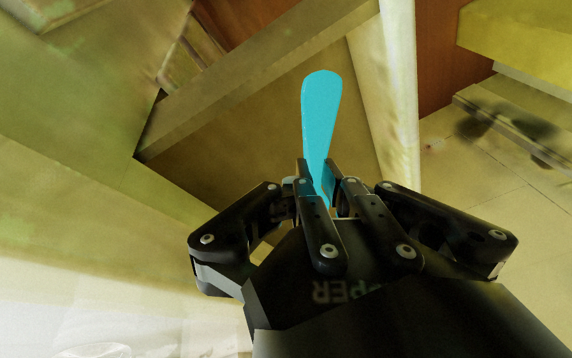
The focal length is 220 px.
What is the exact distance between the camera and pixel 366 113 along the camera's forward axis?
0.31 m

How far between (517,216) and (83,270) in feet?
4.37

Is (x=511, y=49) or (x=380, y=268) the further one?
(x=511, y=49)

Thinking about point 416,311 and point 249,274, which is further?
point 249,274

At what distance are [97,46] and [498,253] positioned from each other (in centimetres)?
31.1

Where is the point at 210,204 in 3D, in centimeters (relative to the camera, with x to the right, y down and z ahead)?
(-13.4, 4.3, 37.6)

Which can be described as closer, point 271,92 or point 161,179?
point 161,179

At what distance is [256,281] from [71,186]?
0.11 m

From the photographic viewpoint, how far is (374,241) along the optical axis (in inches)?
3.37

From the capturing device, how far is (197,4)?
0.57m

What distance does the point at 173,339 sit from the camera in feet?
0.88

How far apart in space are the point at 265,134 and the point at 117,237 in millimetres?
210

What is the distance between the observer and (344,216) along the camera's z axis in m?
0.14

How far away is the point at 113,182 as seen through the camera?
0.14 m

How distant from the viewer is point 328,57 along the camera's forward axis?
0.24 metres

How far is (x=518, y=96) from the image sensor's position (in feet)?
3.72

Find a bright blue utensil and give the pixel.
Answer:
[319,112]

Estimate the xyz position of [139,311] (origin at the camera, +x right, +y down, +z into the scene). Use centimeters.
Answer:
(-10.6, 9.4, 15.6)
